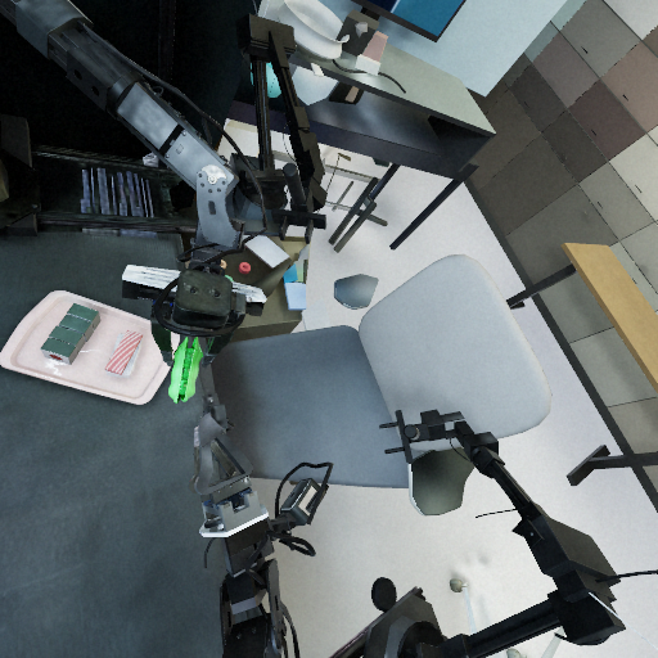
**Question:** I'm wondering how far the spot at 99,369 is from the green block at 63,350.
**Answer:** about 6.1cm

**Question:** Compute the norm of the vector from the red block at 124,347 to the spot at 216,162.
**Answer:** about 37.9cm

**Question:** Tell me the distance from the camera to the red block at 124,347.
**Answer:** about 53.6cm

